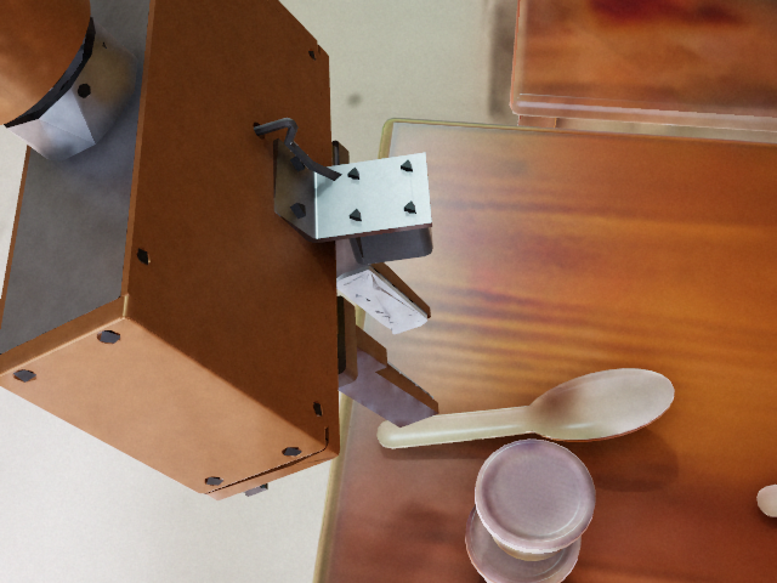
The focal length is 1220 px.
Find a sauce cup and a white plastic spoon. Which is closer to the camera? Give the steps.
Sauce cup: at (533, 507), depth ≈ 41.4 cm
White plastic spoon: at (613, 402), depth ≈ 48.4 cm
Depths: 41.4 < 48.4
Answer: sauce cup
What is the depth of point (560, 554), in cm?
43.0
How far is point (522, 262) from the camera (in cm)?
53.2
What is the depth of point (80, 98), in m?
0.30
